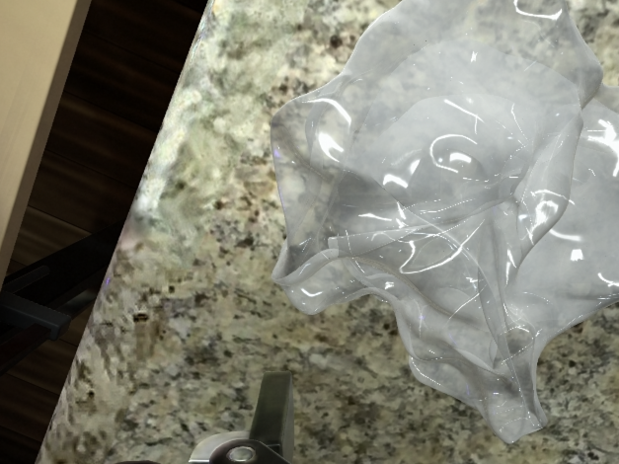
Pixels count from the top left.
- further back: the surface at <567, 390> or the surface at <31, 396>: The surface at <31, 396>.
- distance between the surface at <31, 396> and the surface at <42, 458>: 1.136 metres.
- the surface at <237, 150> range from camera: 0.330 metres.
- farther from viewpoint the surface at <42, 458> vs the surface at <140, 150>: The surface at <140, 150>.
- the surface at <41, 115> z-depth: 0.384 metres.
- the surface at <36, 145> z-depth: 0.393 metres.
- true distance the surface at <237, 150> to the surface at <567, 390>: 0.239 metres.
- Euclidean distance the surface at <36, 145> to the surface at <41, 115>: 0.022 metres.
